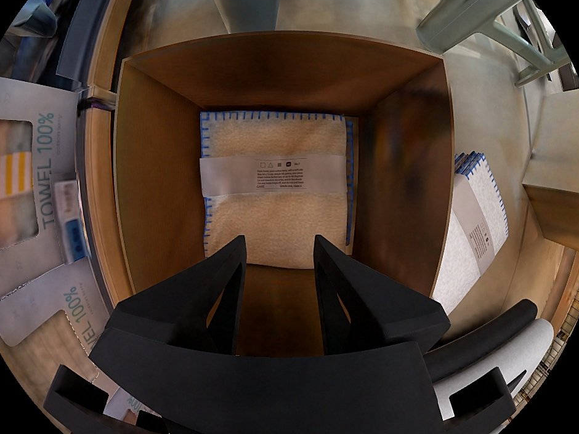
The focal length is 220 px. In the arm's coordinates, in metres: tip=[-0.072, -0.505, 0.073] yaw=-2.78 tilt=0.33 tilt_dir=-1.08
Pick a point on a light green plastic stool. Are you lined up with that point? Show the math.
Light green plastic stool: at (448, 20)
Where the gripper would land: (285, 202)
Offset right in the image: about 0.239 m
Offset up in the image: about 0.270 m
Image right, in the arm's axes = (cos(yaw), sin(yaw)) = (cos(-2.78), sin(-2.78)) = (-0.935, -0.354)
Image up, in the arm's axes = (-sin(yaw), cos(yaw)) = (0.354, -0.935)
Move = offset right * image right + offset up * image up = 0.239 * (-0.935, -0.354) + 0.270 * (0.354, -0.935) = (-0.128, -0.337) m
Goal = tip + move = (-0.072, -0.505) + (-0.128, -0.337) = (-0.200, -0.842) m
Length of the move = sqrt((-0.128)^2 + (-0.337)^2) = 0.360 m
Lined up (within 0.02 m)? 0.360 >= 0.02, so no
